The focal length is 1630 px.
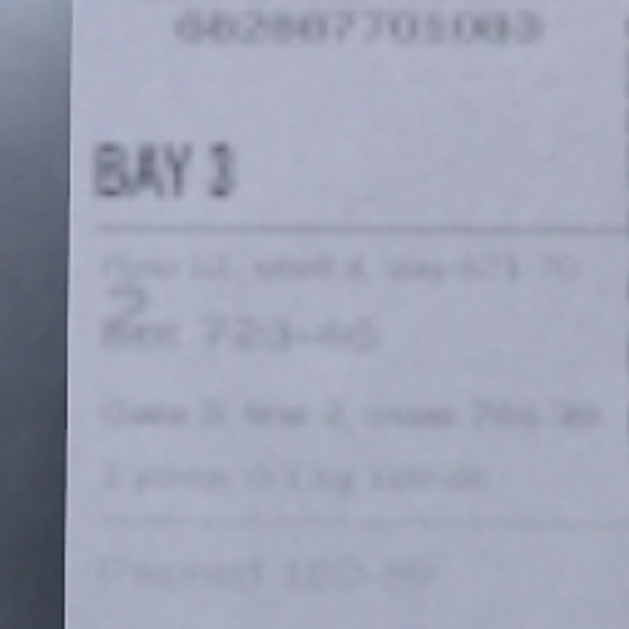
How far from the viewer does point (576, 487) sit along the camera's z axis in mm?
180

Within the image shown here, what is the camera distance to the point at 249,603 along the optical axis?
0.180 meters

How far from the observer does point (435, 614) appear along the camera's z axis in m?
0.180

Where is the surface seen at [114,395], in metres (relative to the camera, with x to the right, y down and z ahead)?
(-0.022, 0.009, 0.180)

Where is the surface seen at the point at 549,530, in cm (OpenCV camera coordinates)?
(2.6, 2.3, 18.0)

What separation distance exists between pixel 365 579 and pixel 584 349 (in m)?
0.035

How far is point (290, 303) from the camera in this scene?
0.180m

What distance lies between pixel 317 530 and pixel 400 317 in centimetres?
2.5

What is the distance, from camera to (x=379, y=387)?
0.591ft

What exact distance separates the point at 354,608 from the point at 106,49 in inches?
2.65

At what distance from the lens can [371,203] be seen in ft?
0.590

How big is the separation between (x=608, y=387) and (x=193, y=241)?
0.158 ft

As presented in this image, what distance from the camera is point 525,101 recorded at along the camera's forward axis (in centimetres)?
18.0

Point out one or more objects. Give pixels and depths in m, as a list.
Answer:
- white shipping label (392, 481): 0.180 m

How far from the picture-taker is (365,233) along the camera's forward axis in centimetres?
18.0
